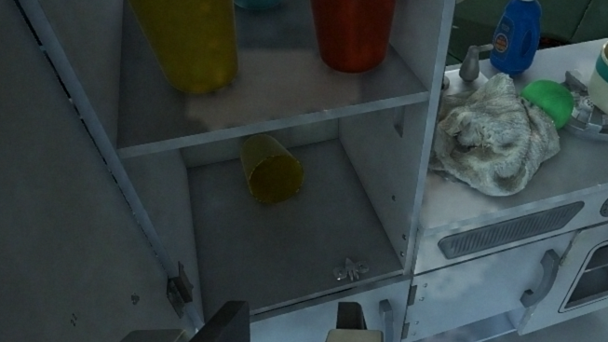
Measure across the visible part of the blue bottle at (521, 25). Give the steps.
Actual size ≈ 6.0 cm
Edge pixels: (500, 19), (539, 31)
Size in pixels = √((539 - 500)² + (31 - 19)²) = 41 px
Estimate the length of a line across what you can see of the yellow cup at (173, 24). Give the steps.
Actual size ≈ 6.5 cm
Edge pixels: (140, 27), (234, 19)
Size in pixels = √((234 - 140)² + (27 - 19)²) = 94 px
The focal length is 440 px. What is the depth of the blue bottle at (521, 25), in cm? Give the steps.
Distance = focal length × actual size / size in pixels = 440 × 6.0 / 41 = 64.4 cm
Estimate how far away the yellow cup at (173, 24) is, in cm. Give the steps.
Distance = focal length × actual size / size in pixels = 440 × 6.5 / 94 = 30.4 cm
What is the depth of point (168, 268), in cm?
40.4
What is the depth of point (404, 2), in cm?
36.1
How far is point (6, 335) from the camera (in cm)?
18.3
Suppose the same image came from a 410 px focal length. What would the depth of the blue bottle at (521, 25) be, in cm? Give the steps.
Distance = focal length × actual size / size in pixels = 410 × 6.0 / 41 = 60.0 cm
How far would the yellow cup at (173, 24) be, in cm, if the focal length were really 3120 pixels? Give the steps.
Distance = focal length × actual size / size in pixels = 3120 × 6.5 / 94 = 215.7 cm
